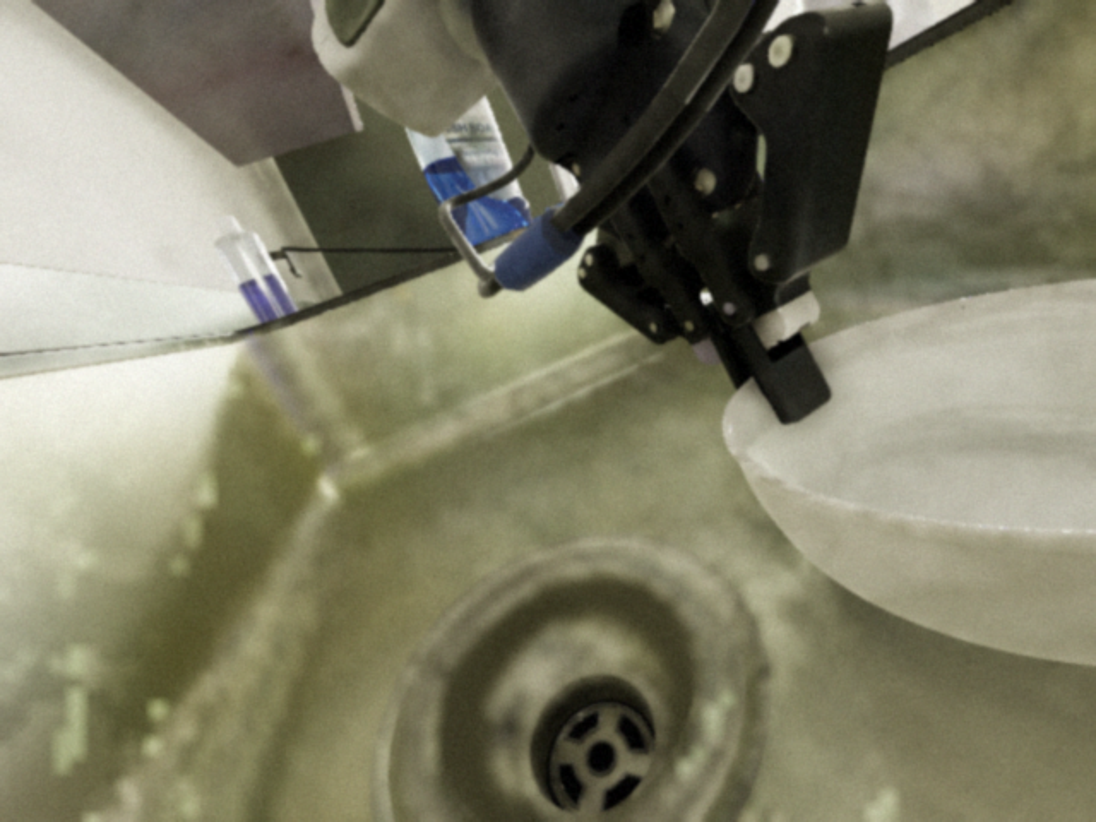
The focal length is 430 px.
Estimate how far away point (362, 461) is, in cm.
35.9
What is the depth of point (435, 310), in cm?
35.9
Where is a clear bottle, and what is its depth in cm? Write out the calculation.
Position in the image: (269, 295)
Opposite edges: (236, 287), (273, 266)
Size in the image = sqrt((273 - 236)**2 + (287 - 266)**2) = 43 px
Real size ~ 5.7 cm
Distance = focal length * real size / size in the image = 430 * 5.7 / 43 = 57.0 cm
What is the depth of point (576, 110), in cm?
14.4
